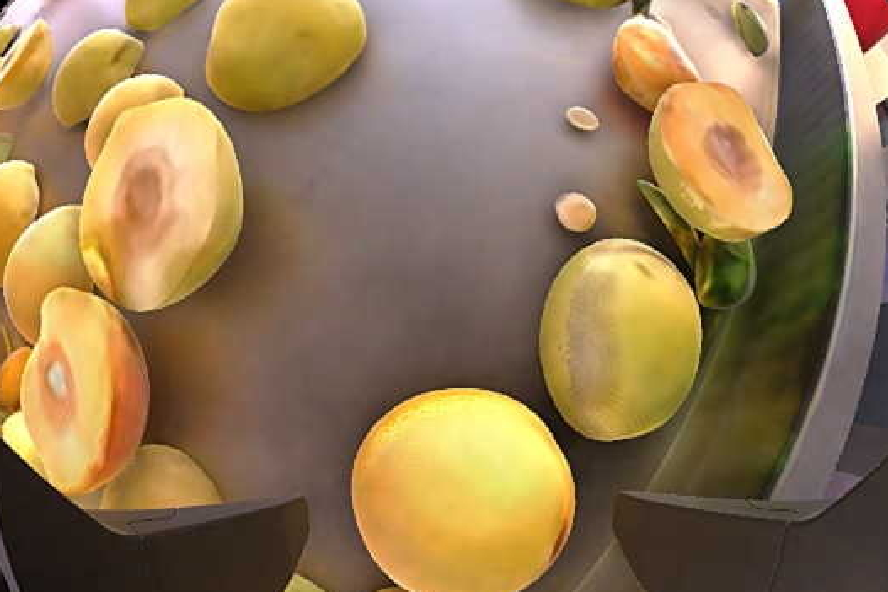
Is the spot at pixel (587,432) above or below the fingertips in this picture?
In the picture, the spot at pixel (587,432) is above the fingertips.
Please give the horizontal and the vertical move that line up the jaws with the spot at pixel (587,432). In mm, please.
Translate 35 mm to the right and 19 mm up.
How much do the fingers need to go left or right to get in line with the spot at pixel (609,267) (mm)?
38 mm to the right, approximately.
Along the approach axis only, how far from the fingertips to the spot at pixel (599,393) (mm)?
6 mm ahead.
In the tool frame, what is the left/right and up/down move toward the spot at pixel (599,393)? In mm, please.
The in-plane displacement from the gripper axis to the spot at pixel (599,393) amounts to 34 mm to the right and 30 mm up.
